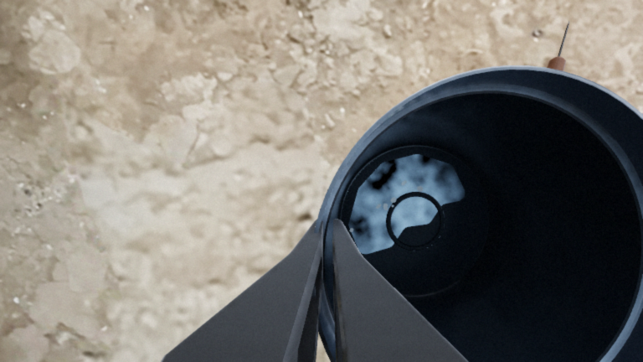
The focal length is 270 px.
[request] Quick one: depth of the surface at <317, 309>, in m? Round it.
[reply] 0.09
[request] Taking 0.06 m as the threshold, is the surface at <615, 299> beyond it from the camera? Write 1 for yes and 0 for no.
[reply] 1
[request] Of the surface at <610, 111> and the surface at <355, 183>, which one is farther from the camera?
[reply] surface at <355, 183>
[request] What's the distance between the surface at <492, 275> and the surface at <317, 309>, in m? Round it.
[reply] 0.14
